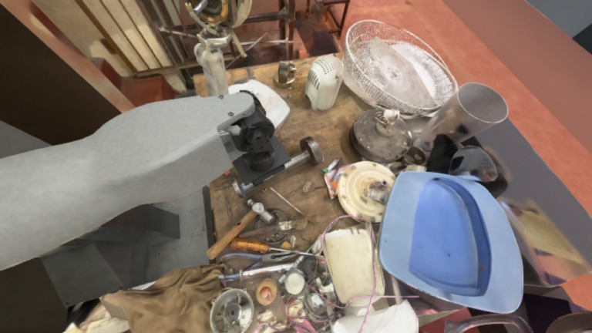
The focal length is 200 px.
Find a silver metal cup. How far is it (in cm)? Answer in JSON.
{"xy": [473, 102], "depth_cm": 51.5}
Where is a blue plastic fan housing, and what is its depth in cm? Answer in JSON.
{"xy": [449, 227], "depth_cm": 40.1}
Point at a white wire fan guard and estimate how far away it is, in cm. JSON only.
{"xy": [378, 70], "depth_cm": 71.8}
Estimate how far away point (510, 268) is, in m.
0.35
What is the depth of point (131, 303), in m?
0.37
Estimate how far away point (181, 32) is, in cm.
125.1
